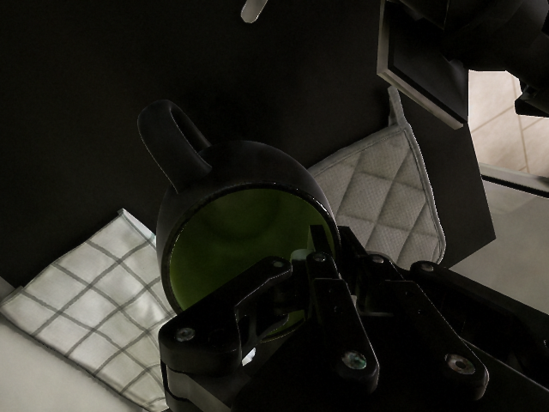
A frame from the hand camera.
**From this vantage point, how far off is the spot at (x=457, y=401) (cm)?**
6.8

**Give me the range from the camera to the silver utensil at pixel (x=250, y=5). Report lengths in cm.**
24.9

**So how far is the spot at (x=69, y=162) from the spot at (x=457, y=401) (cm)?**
31.0

